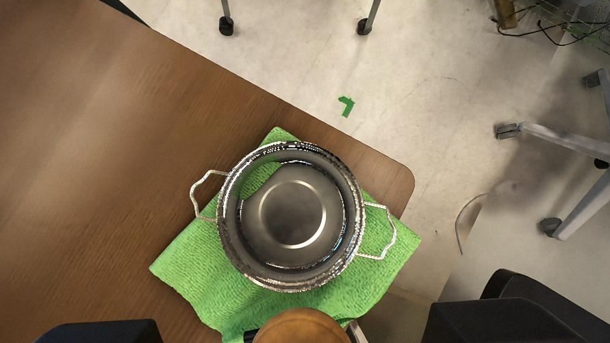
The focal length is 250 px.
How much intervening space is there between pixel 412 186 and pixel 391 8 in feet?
3.519

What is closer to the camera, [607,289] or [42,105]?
[42,105]

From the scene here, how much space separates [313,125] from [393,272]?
13.5 cm

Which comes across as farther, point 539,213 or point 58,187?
point 539,213

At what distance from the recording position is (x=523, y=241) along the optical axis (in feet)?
3.233

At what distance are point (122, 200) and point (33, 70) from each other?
13.7cm

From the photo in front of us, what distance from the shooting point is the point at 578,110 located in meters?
1.052

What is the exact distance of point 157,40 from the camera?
0.212 meters

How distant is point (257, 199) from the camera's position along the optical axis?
19.6cm

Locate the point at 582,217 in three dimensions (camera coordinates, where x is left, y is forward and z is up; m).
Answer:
(-0.949, 0.897, -0.156)

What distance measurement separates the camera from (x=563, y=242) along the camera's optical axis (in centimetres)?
100.0

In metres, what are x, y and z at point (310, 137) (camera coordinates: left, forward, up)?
(-0.004, 0.217, 0.030)

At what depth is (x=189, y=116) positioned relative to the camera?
0.686ft

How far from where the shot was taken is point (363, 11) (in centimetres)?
100.0

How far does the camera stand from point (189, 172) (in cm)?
20.5

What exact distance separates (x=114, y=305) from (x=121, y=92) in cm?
17.5

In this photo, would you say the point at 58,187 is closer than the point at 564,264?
Yes
